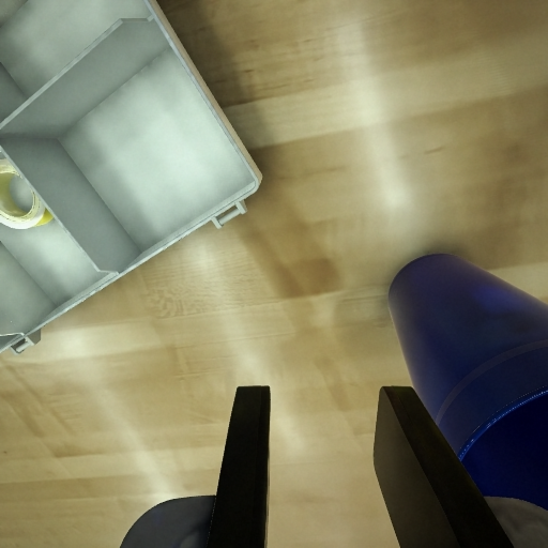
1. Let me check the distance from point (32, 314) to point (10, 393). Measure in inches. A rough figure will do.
about 5in
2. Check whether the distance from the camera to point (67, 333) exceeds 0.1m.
yes
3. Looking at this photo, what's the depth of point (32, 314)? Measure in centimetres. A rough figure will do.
about 26cm
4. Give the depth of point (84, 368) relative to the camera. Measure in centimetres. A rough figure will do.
about 30cm
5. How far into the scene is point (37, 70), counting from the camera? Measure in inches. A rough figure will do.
about 9in
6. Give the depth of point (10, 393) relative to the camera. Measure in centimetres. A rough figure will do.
about 32cm
